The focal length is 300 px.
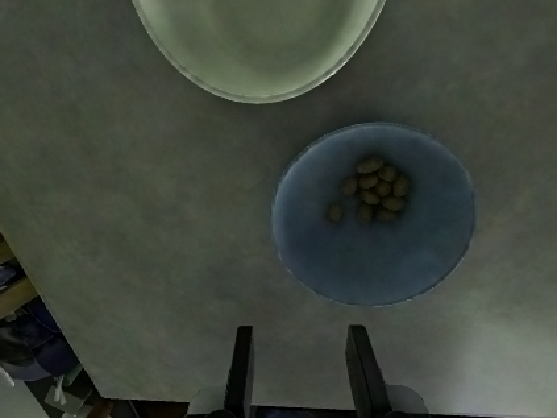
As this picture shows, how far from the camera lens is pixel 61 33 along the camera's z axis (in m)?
0.29

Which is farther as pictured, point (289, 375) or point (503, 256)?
point (289, 375)

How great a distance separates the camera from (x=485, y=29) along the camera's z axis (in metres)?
0.23

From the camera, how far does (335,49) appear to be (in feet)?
0.73

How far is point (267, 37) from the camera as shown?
0.25 m

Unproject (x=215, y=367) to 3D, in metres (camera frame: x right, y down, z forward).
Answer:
(-0.092, 0.233, 0.421)

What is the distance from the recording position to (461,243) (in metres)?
0.22

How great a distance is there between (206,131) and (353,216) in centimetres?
16.6

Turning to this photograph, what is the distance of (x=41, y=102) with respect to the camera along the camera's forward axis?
0.32 metres

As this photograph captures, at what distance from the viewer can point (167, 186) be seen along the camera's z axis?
0.33 metres

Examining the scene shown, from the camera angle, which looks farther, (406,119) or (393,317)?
(393,317)

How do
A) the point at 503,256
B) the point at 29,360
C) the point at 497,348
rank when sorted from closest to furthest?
the point at 503,256
the point at 497,348
the point at 29,360

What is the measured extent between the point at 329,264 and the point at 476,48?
0.21 metres

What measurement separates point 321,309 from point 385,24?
28.5 centimetres

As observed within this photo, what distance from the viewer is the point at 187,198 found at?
32.7 cm

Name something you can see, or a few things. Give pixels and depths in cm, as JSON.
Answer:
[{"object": "blue bowl", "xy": [429, 224], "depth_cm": 25.9}]

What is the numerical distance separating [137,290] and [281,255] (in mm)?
250

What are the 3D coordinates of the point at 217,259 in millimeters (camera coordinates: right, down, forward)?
(-71, 61, 349)
